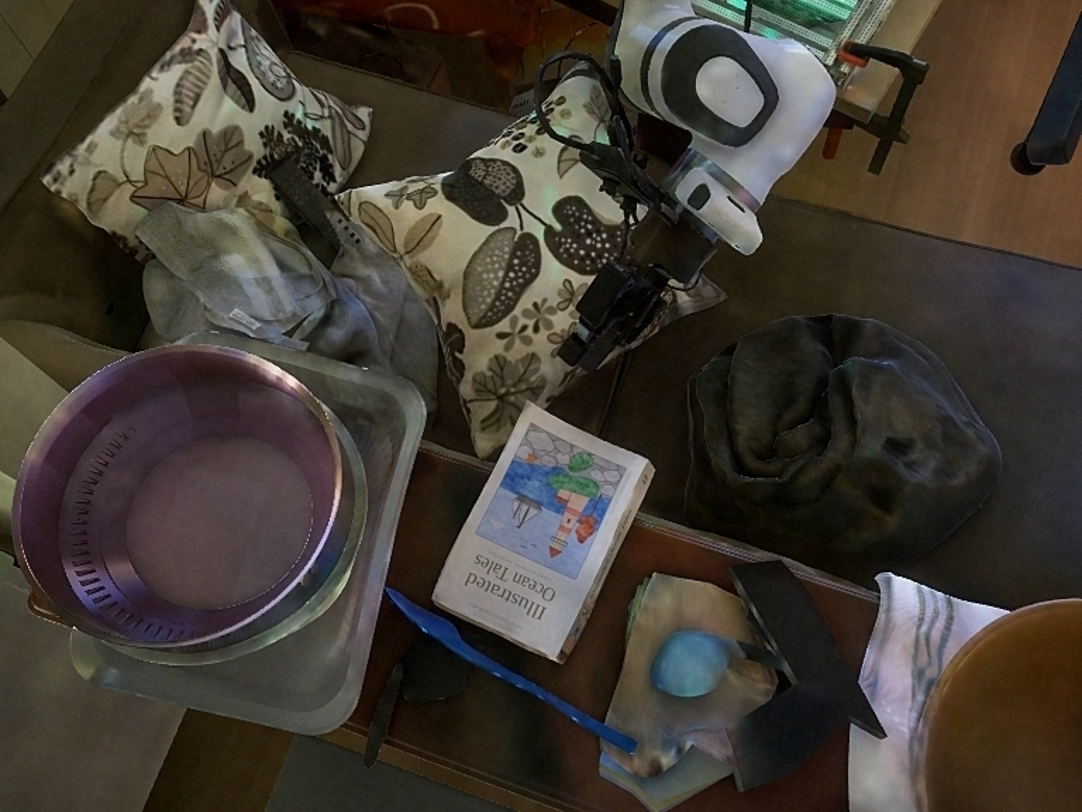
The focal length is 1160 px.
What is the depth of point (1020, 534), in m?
1.631
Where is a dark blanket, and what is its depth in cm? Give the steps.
Position in the image: (871, 403)
Endpoints: (687, 402), (1001, 468)
Apparent size = sqrt((1001 - 687)^2 + (468 - 402)^2) = 321 px
Physical size ≈ 43.6 cm
Distance from the camera = focal length * physical size / apparent size = 1160 * 43.6 / 321 = 157.6 cm
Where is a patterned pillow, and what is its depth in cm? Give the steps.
Position in the image: (206, 85)
Endpoints: (136, 88), (300, 222)
Apparent size = sqrt((300 - 136)^2 + (222 - 88)^2) = 212 px
Physical size ≈ 30.5 cm
Distance from the camera = focal length * physical size / apparent size = 1160 * 30.5 / 212 = 166.9 cm
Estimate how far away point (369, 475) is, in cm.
106.9
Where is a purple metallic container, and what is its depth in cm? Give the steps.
Position in the image: (165, 542)
Endpoints: (18, 472), (352, 523)
Apparent size = sqrt((352 - 18)^2 + (523 - 472)^2) = 338 px
Physical size ≈ 25.2 cm
Distance from the camera = focal length * physical size / apparent size = 1160 * 25.2 / 338 = 86.5 cm
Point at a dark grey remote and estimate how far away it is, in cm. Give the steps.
Position in the image: (324, 210)
Endpoints: (278, 167), (354, 252)
Apparent size = sqrt((354 - 278)^2 + (252 - 167)^2) = 114 px
Physical size ≈ 17.1 cm
Distance from the camera = focal length * physical size / apparent size = 1160 * 17.1 / 114 = 174.0 cm
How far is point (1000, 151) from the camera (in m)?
2.395
